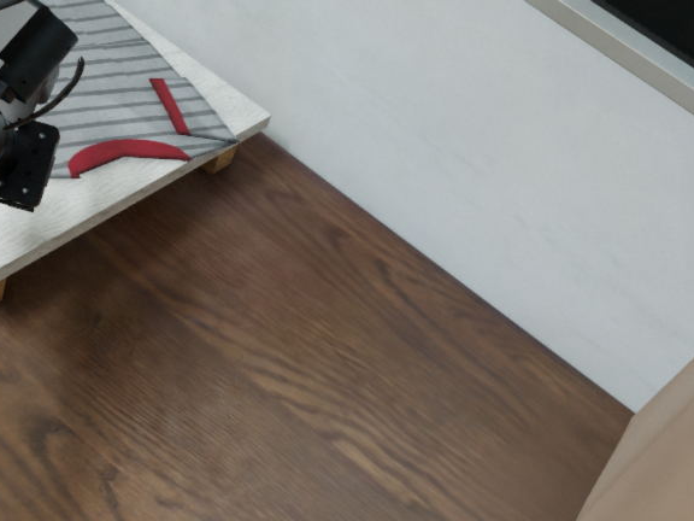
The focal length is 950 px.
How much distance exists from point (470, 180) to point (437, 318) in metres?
0.18

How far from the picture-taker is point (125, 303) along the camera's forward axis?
1.01 meters

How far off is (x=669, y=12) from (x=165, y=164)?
0.57 metres

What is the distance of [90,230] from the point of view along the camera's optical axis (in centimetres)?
106.4

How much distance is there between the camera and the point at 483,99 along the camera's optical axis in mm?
1116

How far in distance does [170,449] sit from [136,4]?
703 millimetres

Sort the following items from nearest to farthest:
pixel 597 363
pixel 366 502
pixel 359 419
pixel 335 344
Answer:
pixel 366 502, pixel 359 419, pixel 335 344, pixel 597 363

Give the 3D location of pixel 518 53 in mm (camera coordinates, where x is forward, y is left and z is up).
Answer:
(1069, -195, 235)

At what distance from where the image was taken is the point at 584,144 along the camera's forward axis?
3.517 ft

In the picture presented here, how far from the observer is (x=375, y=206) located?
4.158ft

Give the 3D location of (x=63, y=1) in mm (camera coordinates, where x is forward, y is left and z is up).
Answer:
(1193, 352, 321)

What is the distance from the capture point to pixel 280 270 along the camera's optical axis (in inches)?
44.53

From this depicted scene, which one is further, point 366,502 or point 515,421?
point 515,421

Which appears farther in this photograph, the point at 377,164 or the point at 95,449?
the point at 377,164

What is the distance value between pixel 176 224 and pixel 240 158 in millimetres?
174

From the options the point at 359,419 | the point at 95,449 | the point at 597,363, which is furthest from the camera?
the point at 597,363

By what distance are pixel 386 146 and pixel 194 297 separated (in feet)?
1.09

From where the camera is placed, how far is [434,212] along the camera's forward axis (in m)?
1.22

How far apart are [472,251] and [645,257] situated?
0.22 metres

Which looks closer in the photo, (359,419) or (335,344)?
(359,419)

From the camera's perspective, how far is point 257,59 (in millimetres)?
1268

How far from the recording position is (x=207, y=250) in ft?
3.64

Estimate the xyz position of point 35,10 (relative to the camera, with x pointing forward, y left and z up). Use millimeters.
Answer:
(635, 205, 165)
